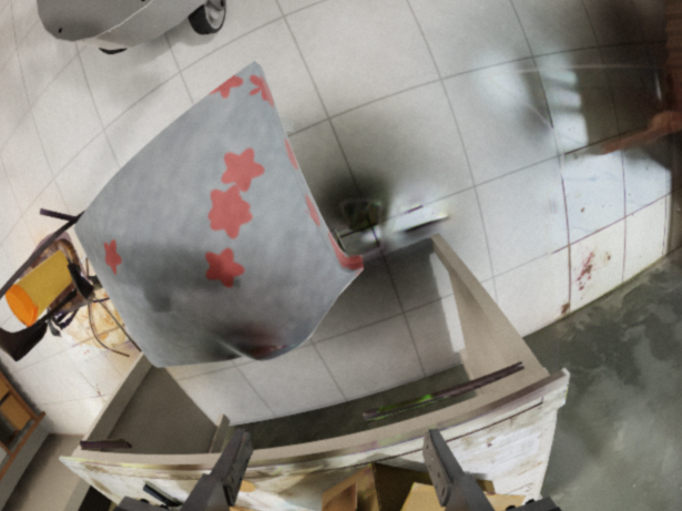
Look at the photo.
| sensor-to-yellow container at <47, 272> distance (mm) | 570 |
| viewer distance to point <467, 295> (mm) | 662 |
| camera-to-point <597, 489> distance (mm) | 470 |
| dist point <293, 425> to point <465, 426> (mm) | 1056 |
| point <104, 279> camera depth (mm) | 421 |
| distance from the yellow container at <47, 272> to point <467, 295> (mm) | 1063 |
